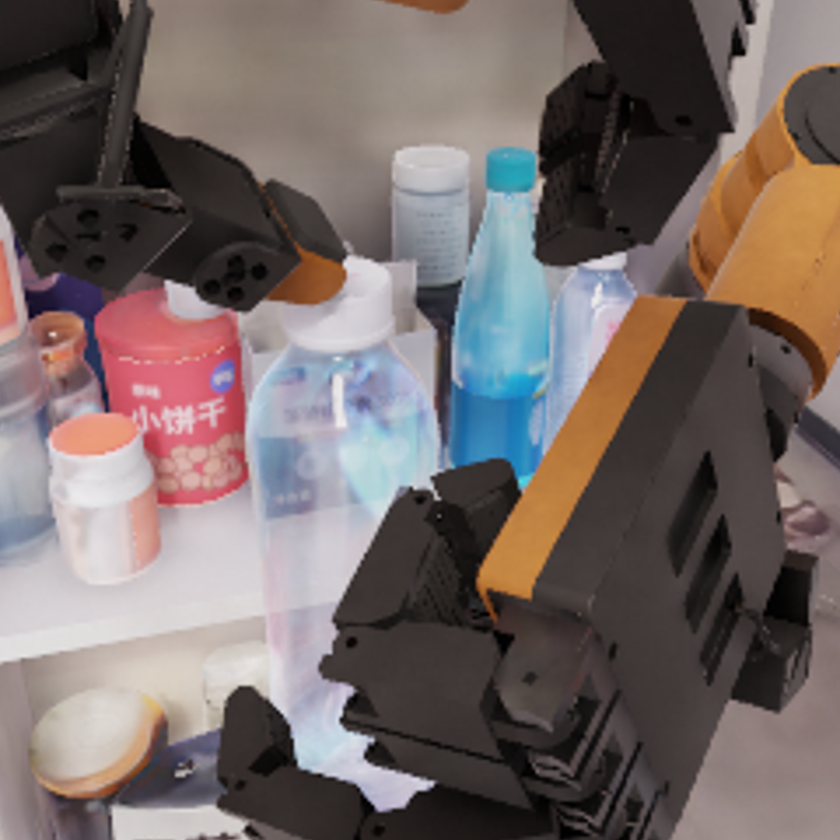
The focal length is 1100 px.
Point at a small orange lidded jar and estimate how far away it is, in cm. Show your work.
Location: (99, 537)
Edge pixels: (59, 533), (156, 514)
Span in the image = √((156 - 59)² + (533 - 514)²) = 99 px
Physical span ≈ 5.6 cm
Distance = focal length × physical span / span in the image = 1100 × 5.6 / 99 = 62.2 cm
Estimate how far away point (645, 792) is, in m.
0.319
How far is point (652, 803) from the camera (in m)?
0.328
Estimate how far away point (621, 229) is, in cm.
28.4
